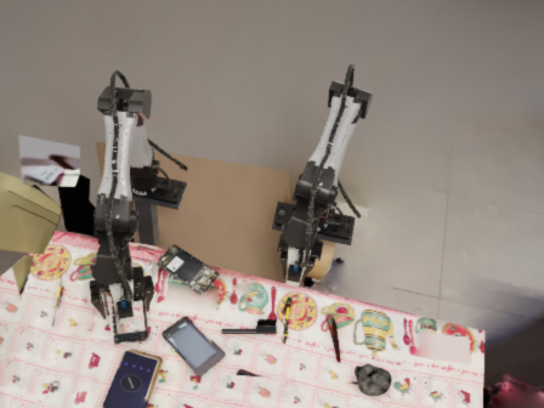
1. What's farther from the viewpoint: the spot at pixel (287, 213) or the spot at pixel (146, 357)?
the spot at pixel (287, 213)
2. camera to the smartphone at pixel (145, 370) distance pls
1.54 m
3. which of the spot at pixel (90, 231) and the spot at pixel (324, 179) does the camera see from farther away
the spot at pixel (90, 231)
